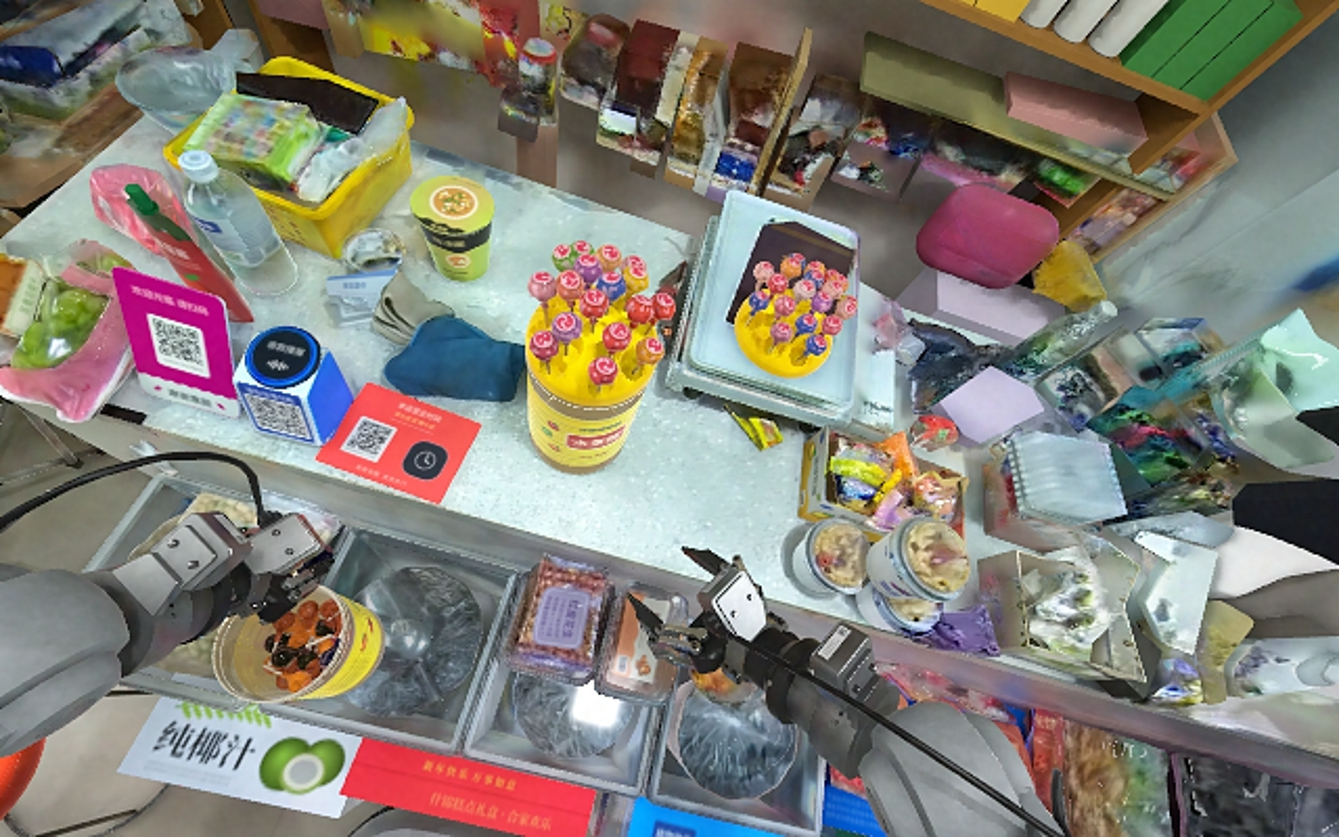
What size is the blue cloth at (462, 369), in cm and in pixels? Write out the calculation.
Physical size ≈ 16.0 cm
Opposite edges: (406, 345), (516, 392)
Size in the image = √((516 - 406)² + (392 - 345)²) = 120 px
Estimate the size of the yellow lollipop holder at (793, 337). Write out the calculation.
Physical size ≈ 15.2 cm
Opposite edges: (765, 370), (820, 261)
Size in the image = √((820 - 765)² + (370 - 261)²) = 122 px
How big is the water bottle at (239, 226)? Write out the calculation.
Physical size ≈ 16.5 cm
Opposite edges: (206, 182), (286, 290)
Size in the image = √((286 - 206)² + (290 - 182)²) = 134 px
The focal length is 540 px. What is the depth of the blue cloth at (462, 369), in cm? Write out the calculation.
Depth = focal length · physical size / size in the image = 540 · 16.0 / 120 = 72.0 cm
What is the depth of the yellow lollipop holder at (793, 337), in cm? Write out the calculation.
Depth = focal length · physical size / size in the image = 540 · 15.2 / 122 = 67.3 cm
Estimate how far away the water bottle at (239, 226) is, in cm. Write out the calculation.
Depth = focal length · physical size / size in the image = 540 · 16.5 / 134 = 66.5 cm
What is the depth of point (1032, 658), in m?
0.728
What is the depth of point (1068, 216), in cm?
145.7
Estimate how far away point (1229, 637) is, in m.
0.713
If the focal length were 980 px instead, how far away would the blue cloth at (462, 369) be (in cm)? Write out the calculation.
Depth = focal length · physical size / size in the image = 980 · 16.0 / 120 = 130.7 cm
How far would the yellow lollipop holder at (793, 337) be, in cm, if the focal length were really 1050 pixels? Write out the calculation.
Depth = focal length · physical size / size in the image = 1050 · 15.2 / 122 = 130.8 cm
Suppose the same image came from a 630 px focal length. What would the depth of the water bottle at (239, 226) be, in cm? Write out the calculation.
Depth = focal length · physical size / size in the image = 630 · 16.5 / 134 = 77.6 cm
